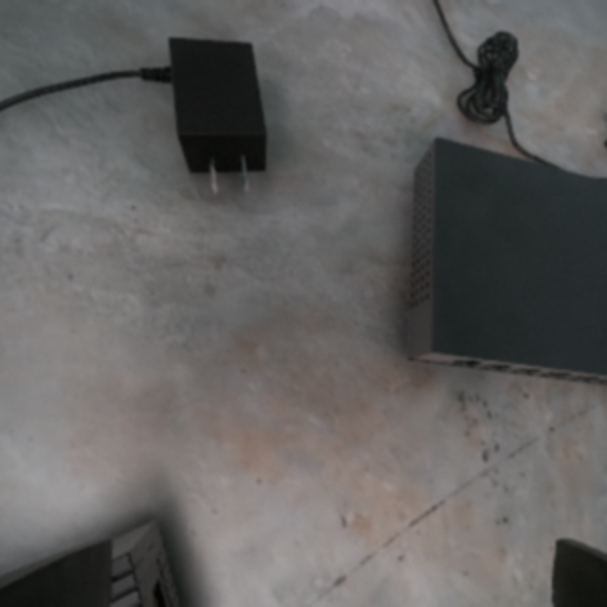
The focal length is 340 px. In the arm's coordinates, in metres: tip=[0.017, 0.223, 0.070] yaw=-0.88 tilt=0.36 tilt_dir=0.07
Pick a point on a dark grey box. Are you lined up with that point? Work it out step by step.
Dark grey box: pixel (497, 226)
Spot straight below the gripper: (301, 497)
Gap right in the picture: about 0.080 m
Gap up in the picture: about 0.109 m
Picture right, in the arm's axes = (cos(yaw), sin(yaw)) = (cos(-0.88), sin(-0.88)) = (0.637, -0.771)
Picture up, in the arm's axes = (-sin(yaw), cos(yaw)) = (0.771, 0.637)
Move = gap right * picture right + gap up * picture up = 0.080 * (0.637, -0.771) + 0.109 * (0.771, 0.637) = (0.135, 0.008) m
Target = tip + move = (0.017, 0.223) + (0.135, 0.008) = (0.152, 0.231) m
Length of the move = sqrt(0.135^2 + 0.008^2) = 0.135 m
Lined up (within 0.02 m)? 0.135 >= 0.02, so no
